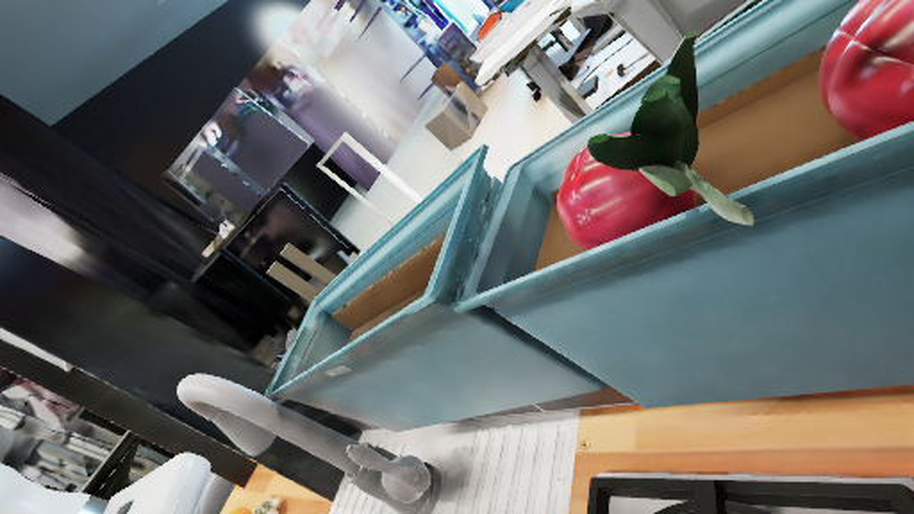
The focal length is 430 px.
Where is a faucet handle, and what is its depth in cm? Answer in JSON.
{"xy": [415, 482], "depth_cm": 32.3}
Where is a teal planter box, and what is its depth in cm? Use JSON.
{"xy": [390, 356], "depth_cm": 24.1}
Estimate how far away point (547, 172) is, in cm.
22.7
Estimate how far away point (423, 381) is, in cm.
26.6
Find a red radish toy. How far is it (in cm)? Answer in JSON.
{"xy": [597, 211], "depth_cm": 13.5}
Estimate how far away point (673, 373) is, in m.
0.19
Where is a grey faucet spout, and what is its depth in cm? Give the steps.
Location: (224, 397)
Edge pixels: (178, 387), (354, 473)
Size in pixels = sqrt((354 - 178)^2 + (473 - 387)^2) = 196 px
Physical size: about 15.1 cm
Distance from the camera = focal length * physical size / size in pixels = 430 * 15.1 / 196 = 33.1 cm
